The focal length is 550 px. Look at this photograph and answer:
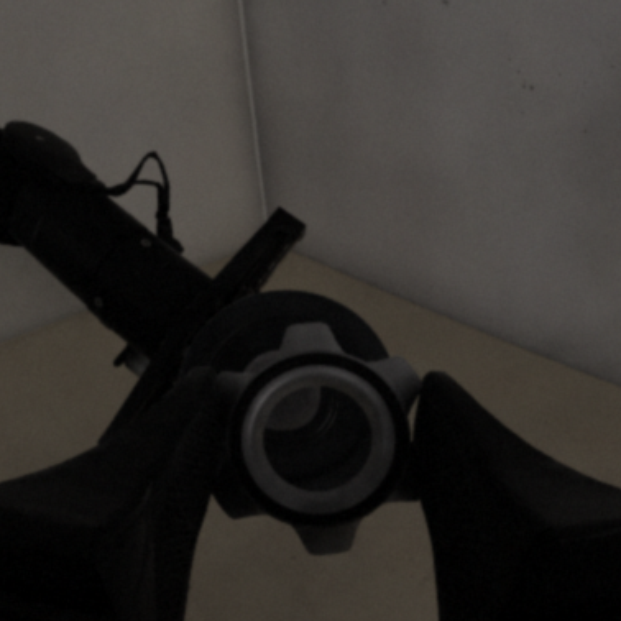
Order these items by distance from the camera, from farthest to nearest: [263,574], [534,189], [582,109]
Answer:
[534,189] > [582,109] > [263,574]

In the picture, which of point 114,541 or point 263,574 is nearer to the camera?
point 114,541

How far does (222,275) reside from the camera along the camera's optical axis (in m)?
0.279

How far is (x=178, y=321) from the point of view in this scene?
0.870 ft

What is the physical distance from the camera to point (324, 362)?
0.114m

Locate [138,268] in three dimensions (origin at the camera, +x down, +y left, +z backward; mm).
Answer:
(-20, 88, -273)

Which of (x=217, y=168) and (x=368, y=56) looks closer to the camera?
(x=368, y=56)

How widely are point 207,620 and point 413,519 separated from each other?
0.632ft

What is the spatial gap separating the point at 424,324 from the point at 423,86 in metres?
0.310

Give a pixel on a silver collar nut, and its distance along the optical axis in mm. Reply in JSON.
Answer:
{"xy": [352, 377], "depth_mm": 114}

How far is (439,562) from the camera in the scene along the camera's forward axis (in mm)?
98

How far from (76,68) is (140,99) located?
0.378 feet

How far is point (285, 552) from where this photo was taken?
0.443 meters

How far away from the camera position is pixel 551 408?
55.0cm

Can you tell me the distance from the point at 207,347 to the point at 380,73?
541mm

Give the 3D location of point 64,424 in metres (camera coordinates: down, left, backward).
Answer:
(0.145, 0.289, -0.604)

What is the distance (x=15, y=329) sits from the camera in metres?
0.780

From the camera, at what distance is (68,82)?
689 mm
